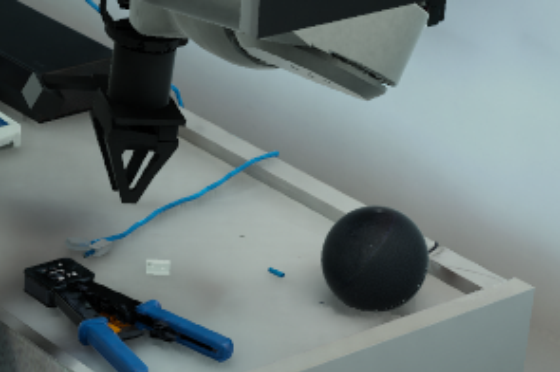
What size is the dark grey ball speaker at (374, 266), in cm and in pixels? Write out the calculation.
Physical span: about 9.8 cm
Endpoints: (374, 204), (374, 313)
Span in pixels = 313 - 204 = 109 px
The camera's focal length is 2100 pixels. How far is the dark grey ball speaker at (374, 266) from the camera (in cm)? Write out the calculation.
Depth = focal length * physical span / span in pixels = 2100 * 9.8 / 109 = 188.8 cm
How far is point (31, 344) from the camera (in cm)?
180.5
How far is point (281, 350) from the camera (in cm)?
185.0
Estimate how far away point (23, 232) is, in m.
2.027
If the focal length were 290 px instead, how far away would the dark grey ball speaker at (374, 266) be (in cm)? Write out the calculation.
Depth = focal length * physical span / span in pixels = 290 * 9.8 / 109 = 26.1 cm
